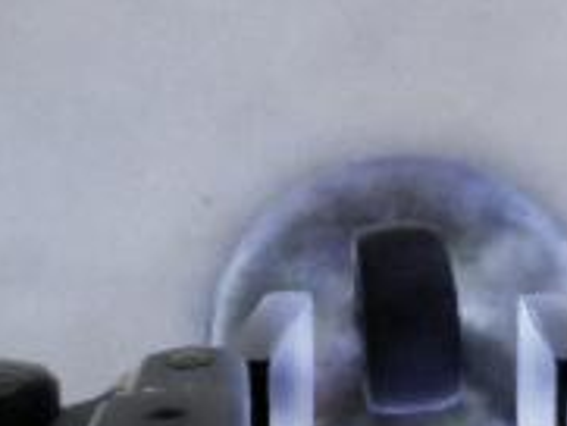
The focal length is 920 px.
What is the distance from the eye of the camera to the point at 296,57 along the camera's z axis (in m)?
0.203

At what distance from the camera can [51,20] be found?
0.702 feet

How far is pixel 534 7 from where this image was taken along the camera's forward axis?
0.651 feet

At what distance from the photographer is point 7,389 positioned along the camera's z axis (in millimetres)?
93

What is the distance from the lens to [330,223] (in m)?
0.177

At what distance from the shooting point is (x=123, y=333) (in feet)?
0.629

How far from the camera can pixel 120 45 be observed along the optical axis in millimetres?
210

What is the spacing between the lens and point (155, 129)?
0.203 metres

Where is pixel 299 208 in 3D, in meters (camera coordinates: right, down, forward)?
(0.003, -0.001, 0.181)

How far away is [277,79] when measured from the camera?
20.2cm

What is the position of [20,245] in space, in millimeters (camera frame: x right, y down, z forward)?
(-53, 6, 200)
